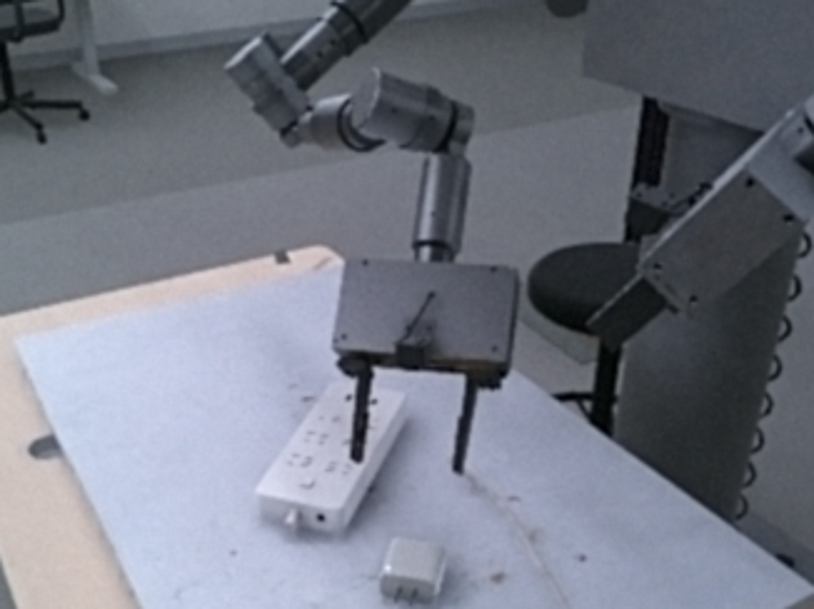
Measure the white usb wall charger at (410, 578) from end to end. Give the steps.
Physical size: about 5.1 cm
Opposite edges: (407, 601), (417, 541)
Size in pixels = sqrt((417 - 407)^2 + (601 - 541)^2) = 61 px
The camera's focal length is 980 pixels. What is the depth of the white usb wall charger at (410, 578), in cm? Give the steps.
Distance = focal length * physical size / size in pixels = 980 * 5.1 / 61 = 81.9 cm
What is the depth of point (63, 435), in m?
1.054
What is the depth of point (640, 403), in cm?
111.5
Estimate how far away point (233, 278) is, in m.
1.436
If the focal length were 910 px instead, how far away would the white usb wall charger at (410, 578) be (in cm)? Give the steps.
Distance = focal length * physical size / size in pixels = 910 * 5.1 / 61 = 76.1 cm
